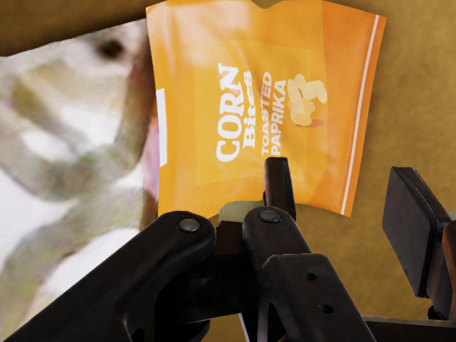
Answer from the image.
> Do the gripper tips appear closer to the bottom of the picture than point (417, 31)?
yes
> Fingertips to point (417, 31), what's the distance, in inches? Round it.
7
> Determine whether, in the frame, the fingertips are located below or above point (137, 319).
above
